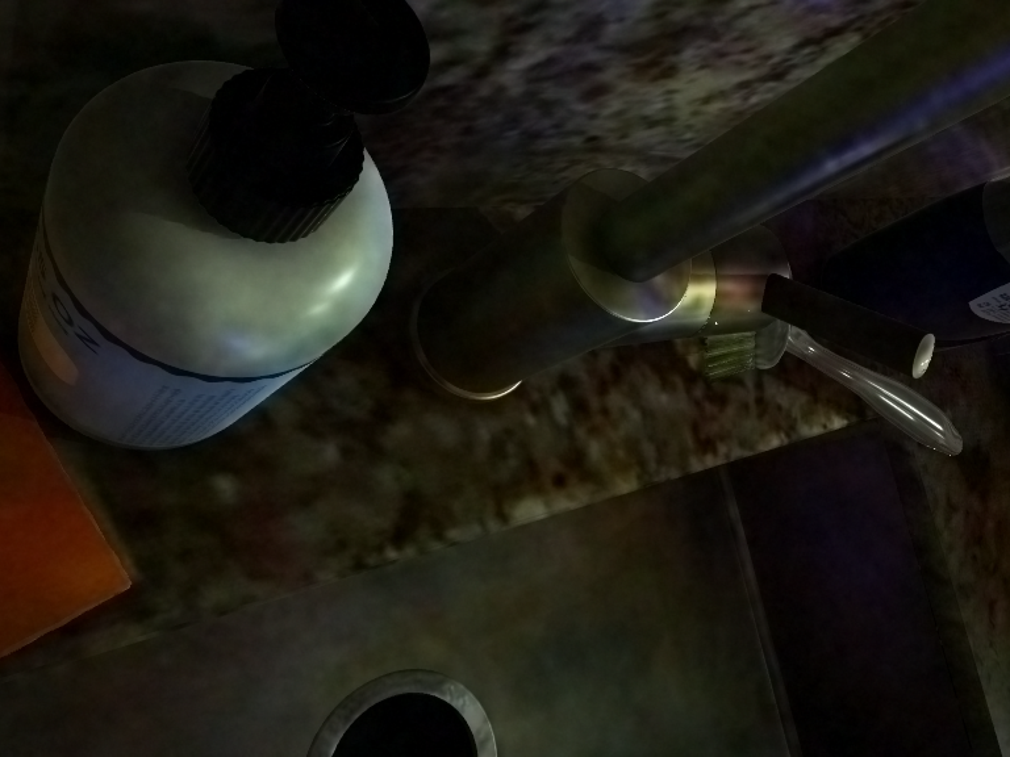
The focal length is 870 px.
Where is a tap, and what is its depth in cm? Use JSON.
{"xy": [455, 320], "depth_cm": 29.2}
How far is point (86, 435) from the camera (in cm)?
24.7
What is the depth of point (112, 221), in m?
0.157
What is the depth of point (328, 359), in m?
0.300
